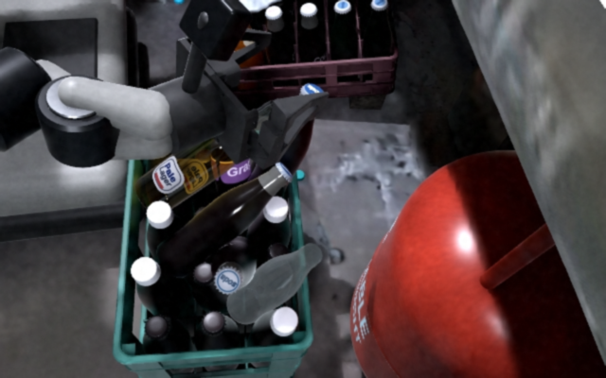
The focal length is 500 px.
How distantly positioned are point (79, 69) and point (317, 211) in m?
0.480

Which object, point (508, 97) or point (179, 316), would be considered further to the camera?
point (179, 316)

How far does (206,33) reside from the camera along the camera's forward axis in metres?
0.352

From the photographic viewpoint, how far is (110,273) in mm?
860

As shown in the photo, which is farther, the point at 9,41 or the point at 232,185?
the point at 9,41

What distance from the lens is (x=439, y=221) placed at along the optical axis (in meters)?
0.512

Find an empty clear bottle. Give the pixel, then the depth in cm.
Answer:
(271, 292), 60.0 cm

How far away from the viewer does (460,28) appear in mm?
1239

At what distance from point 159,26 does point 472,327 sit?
3.190 feet

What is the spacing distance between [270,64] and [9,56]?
2.089ft

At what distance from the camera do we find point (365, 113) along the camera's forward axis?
1.081 m

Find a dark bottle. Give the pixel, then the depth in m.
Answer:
(211,232), 0.615 m

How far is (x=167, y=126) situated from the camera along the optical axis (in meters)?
0.386

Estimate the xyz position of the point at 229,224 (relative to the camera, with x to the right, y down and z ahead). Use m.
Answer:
(-0.090, 0.044, 0.613)

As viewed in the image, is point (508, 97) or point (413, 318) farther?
point (413, 318)

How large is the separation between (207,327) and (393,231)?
25.1 centimetres

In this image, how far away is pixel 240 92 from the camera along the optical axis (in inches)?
39.81

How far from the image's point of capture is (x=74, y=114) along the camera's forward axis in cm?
36.0

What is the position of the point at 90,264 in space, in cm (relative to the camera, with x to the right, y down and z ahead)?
(-36.7, 13.0, 86.4)
